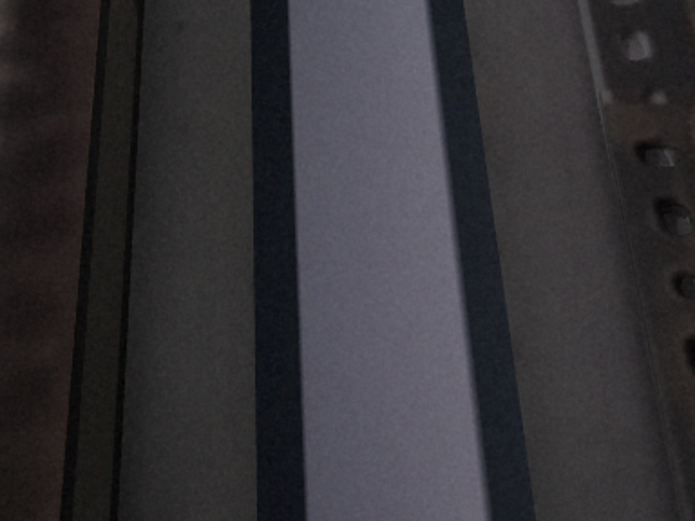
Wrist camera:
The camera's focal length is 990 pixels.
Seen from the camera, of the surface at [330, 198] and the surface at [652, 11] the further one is the surface at [652, 11].
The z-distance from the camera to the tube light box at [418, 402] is 19.8 centimeters.
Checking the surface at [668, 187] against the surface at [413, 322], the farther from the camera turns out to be the surface at [668, 187].
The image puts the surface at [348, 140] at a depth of 22.4 centimeters.
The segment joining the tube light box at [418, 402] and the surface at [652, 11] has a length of 15.8 centimeters.
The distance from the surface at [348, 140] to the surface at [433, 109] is 2.1 centimeters.
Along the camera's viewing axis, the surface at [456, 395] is 19.9 centimeters out.
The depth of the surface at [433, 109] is 22.7 centimeters.
